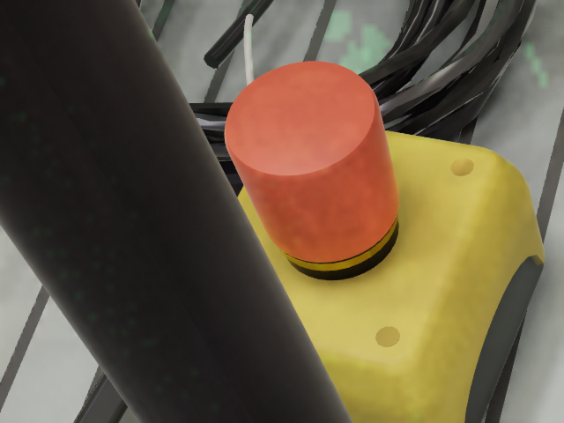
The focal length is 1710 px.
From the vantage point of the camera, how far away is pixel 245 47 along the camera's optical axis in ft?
1.682

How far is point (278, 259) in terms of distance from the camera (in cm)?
44.4

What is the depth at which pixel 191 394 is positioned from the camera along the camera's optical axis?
0.638 ft

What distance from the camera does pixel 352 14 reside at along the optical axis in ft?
1.871

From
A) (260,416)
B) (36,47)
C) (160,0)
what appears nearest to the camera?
(36,47)

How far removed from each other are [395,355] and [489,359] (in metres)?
0.048

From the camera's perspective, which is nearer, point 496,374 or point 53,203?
point 53,203

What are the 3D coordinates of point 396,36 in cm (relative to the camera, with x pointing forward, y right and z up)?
(55.9, 3.7, 5.7)

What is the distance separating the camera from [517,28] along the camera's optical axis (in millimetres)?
513

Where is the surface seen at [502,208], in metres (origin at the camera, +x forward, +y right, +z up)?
(0.446, 0.057, 0.001)

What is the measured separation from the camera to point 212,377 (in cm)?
19.3

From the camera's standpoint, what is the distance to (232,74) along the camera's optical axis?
22.40 inches

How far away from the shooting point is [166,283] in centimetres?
18.0

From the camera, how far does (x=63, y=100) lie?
0.518 ft

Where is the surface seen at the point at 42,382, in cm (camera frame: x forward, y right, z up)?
(51.4, -7.2, -5.1)

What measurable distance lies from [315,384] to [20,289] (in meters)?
0.340

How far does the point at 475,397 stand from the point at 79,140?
0.304 m

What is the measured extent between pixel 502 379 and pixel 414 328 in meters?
0.061

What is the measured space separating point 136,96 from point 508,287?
306 mm

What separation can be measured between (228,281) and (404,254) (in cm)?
25.1

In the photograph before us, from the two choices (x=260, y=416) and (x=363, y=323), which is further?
(x=363, y=323)

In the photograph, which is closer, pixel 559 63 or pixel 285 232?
pixel 285 232

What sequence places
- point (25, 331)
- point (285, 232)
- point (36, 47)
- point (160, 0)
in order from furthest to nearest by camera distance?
point (160, 0) > point (25, 331) > point (285, 232) > point (36, 47)
